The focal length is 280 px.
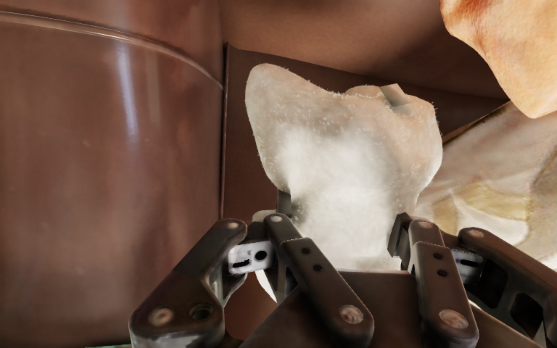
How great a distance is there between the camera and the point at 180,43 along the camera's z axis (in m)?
0.19

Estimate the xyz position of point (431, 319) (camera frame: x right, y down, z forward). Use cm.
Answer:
(3.8, 3.6, 7.1)

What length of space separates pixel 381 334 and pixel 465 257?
66 mm

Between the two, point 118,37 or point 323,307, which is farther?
point 118,37

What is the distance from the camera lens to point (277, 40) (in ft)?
1.04

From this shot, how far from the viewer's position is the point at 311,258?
0.298 ft

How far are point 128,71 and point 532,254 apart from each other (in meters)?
0.29

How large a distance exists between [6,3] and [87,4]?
3.6 cm

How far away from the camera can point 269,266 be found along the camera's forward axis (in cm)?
12.2

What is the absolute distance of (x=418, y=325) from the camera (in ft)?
0.25

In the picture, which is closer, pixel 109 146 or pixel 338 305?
pixel 338 305

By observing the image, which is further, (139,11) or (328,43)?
(328,43)

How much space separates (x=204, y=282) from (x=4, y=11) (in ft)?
0.54

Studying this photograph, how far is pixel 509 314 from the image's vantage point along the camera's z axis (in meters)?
0.10

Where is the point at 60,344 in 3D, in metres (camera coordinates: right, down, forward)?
(-0.137, 0.107, 0.177)

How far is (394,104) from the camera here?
13.5 cm

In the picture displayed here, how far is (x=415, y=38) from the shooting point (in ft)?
0.89
